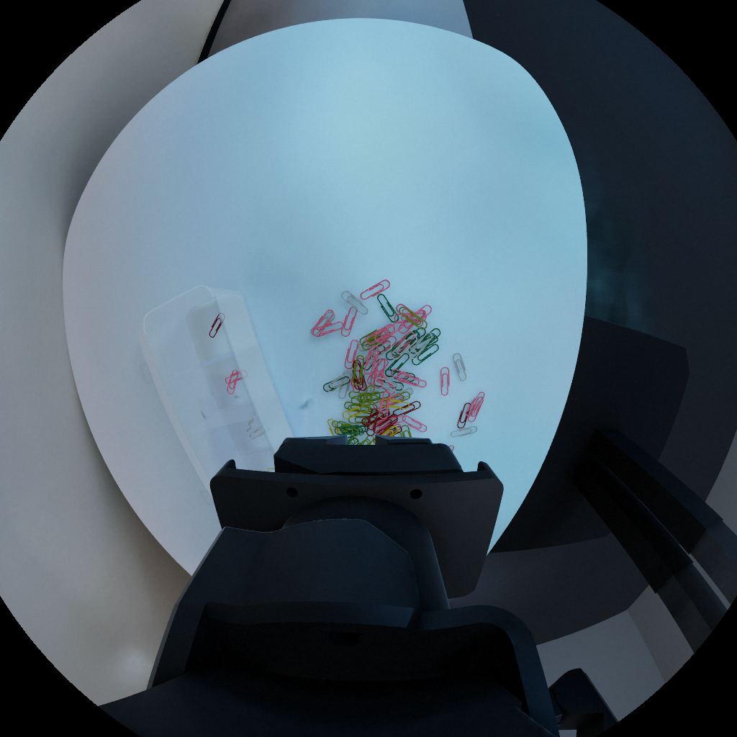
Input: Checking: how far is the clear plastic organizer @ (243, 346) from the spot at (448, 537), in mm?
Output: Approx. 210 mm.
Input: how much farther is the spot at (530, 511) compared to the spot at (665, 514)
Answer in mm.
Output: Approx. 307 mm.
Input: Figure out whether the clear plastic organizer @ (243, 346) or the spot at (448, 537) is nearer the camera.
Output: The spot at (448, 537).
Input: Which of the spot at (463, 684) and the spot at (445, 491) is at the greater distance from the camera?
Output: The spot at (445, 491).
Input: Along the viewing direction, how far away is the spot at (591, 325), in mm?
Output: Approx. 453 mm.
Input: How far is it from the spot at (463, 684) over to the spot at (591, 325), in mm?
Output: Approx. 602 mm.
